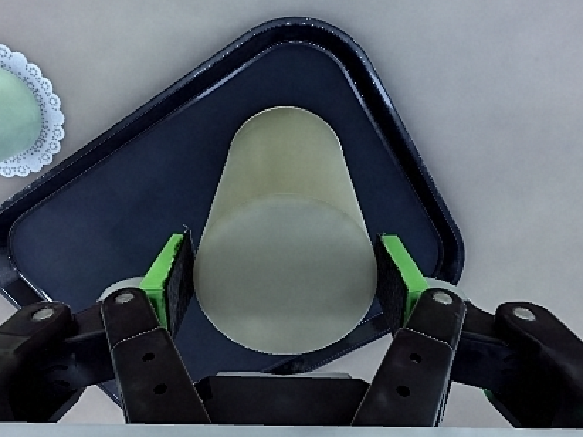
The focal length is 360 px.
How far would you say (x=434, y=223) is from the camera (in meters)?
0.30

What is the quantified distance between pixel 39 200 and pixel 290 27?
23.5 centimetres

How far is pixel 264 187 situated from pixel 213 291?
0.134ft

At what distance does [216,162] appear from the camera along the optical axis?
0.27 m

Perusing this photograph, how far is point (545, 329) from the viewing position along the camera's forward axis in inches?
3.53

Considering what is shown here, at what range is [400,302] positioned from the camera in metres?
0.11

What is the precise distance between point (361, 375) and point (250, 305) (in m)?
0.28

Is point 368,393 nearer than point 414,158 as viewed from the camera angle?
Yes

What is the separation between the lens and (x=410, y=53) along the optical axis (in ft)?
0.81

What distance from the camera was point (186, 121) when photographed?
0.26m

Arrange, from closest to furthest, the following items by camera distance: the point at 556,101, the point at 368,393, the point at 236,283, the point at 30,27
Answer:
the point at 368,393 → the point at 236,283 → the point at 30,27 → the point at 556,101

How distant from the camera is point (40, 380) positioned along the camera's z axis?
3.75 inches

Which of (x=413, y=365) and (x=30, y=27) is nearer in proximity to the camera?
(x=413, y=365)

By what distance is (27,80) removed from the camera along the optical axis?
0.815ft

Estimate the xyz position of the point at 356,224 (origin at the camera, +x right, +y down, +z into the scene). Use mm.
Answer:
(22, 2, 123)

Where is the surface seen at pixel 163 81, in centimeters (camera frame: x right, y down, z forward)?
(-9.3, -10.1, 25.2)
